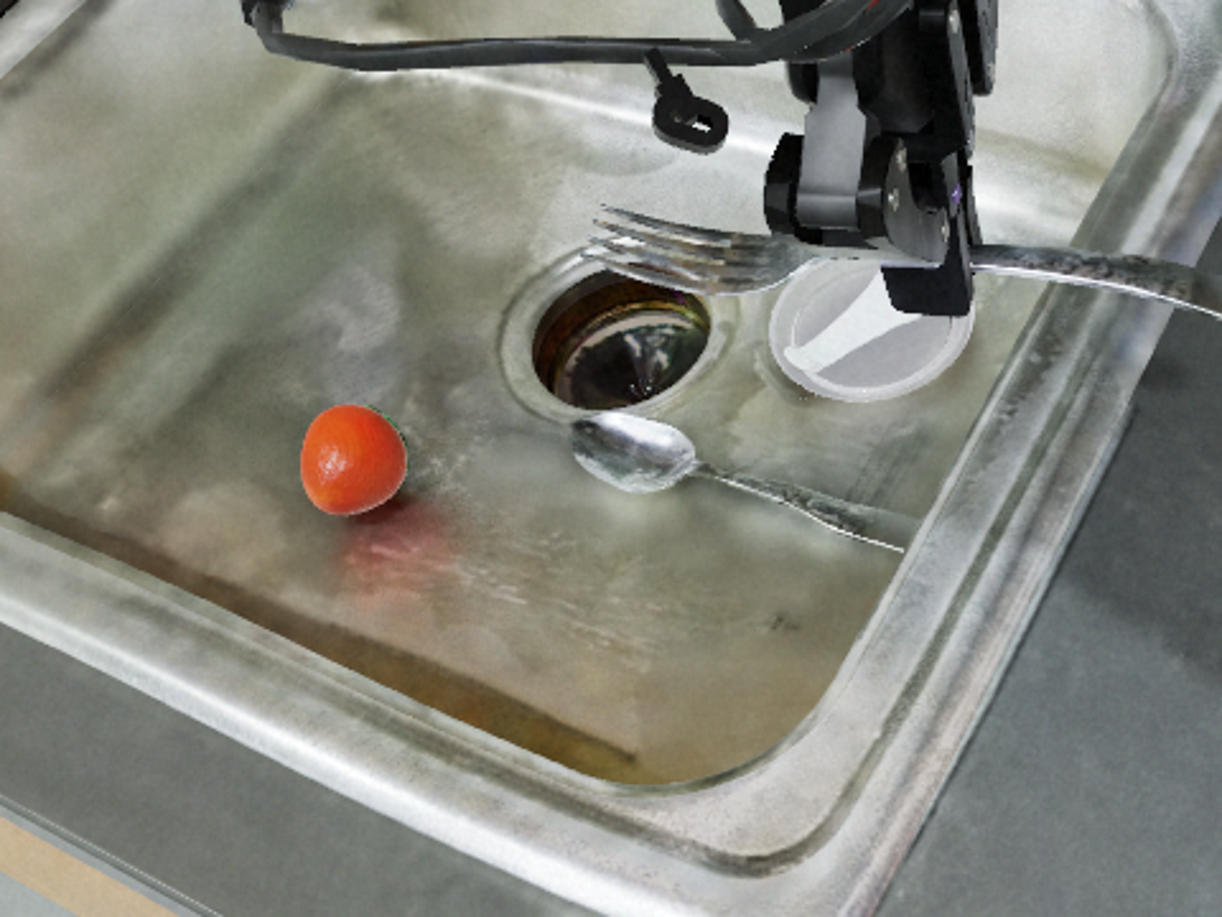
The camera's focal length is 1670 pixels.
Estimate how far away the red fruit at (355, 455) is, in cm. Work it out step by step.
Real size ≈ 4.5 cm
Edge pixels: (355, 405), (355, 513)
Size in the image = 513 − 405 = 108 px
Distance from the camera = focal length × real size / size in the image = 1670 × 4.5 / 108 = 69.6 cm
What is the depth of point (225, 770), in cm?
50.6
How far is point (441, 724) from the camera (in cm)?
49.9
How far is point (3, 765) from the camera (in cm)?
52.1
